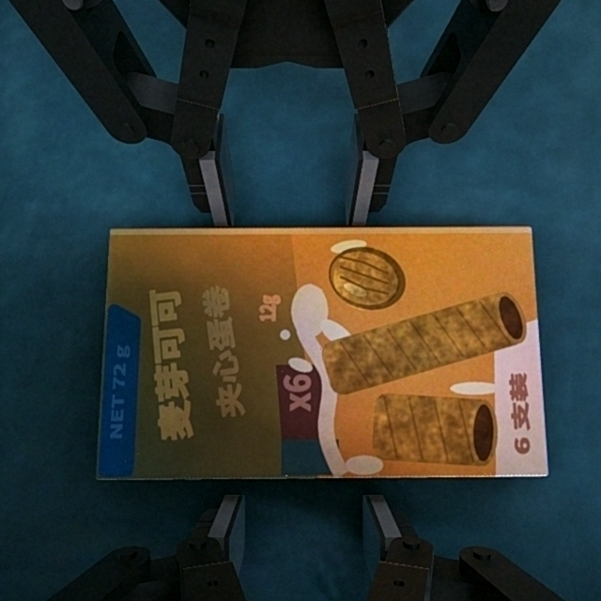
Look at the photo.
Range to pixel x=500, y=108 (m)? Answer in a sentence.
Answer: I'd estimate 0.221 metres.
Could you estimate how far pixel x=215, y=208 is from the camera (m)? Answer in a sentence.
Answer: The depth is 0.190 metres.
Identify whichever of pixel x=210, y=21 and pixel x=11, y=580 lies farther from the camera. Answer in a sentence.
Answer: Pixel x=11, y=580 is further.
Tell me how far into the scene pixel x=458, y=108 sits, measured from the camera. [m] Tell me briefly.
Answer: Maybe 0.151 metres.
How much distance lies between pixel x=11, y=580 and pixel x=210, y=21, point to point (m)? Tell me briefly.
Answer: Around 0.204 metres, point to point.
